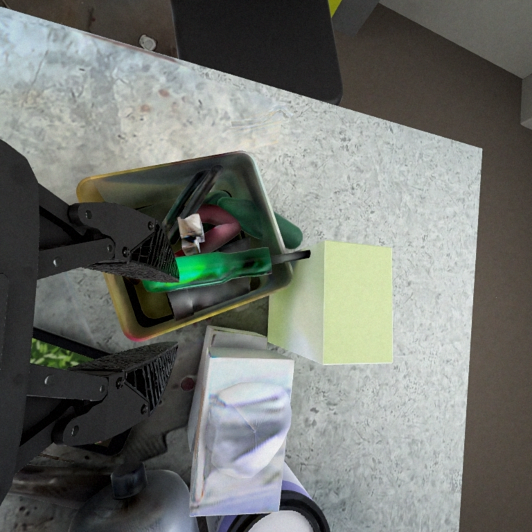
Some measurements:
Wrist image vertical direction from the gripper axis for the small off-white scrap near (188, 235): Up
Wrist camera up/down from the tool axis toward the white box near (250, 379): Down
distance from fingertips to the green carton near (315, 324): 10 cm
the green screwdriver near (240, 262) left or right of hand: Right
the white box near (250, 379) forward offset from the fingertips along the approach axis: 3 cm
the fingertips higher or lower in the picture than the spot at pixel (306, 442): Higher
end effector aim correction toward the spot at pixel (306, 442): 8 cm right, then 15 cm down
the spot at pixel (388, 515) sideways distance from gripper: 17 cm right
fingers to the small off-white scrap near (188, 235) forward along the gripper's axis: 5 cm
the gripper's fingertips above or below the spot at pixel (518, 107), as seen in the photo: Below
